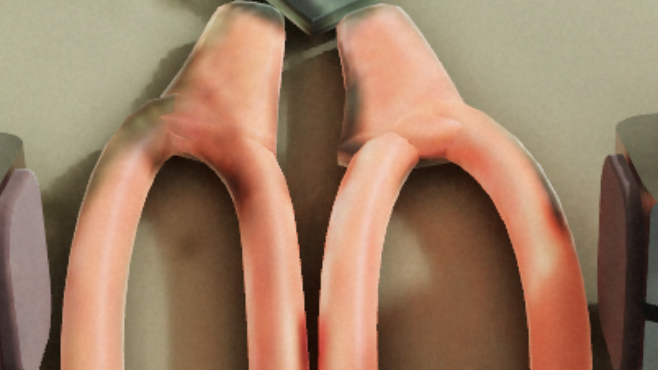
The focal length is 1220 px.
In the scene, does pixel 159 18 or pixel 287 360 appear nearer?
pixel 287 360

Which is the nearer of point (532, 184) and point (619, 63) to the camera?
point (532, 184)

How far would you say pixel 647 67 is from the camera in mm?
247

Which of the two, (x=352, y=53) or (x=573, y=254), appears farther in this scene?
(x=352, y=53)

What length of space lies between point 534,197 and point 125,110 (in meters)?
0.084

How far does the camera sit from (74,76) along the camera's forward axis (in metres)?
0.250

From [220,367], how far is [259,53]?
2.42 inches

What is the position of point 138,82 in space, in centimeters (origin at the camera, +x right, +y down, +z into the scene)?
(-3.9, -2.1, 24.8)

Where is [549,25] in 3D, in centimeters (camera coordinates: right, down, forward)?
(4.6, -3.3, 25.3)

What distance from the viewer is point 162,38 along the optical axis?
25.4cm

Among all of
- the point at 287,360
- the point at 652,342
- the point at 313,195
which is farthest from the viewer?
the point at 313,195

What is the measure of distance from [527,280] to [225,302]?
0.055 metres

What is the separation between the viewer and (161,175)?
237 millimetres

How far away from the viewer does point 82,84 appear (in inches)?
9.78

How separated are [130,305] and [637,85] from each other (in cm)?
10.9

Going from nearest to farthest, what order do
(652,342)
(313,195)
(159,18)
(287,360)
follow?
(652,342) → (287,360) → (313,195) → (159,18)

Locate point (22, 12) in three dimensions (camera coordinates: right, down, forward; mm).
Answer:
(-65, -36, 258)

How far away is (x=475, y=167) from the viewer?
0.743 feet

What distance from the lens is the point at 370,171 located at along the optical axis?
0.220 meters

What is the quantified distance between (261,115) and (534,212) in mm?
54

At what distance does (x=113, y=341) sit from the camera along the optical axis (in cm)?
20.8

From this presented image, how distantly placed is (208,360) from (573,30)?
0.102 metres

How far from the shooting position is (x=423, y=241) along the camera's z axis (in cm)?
22.9
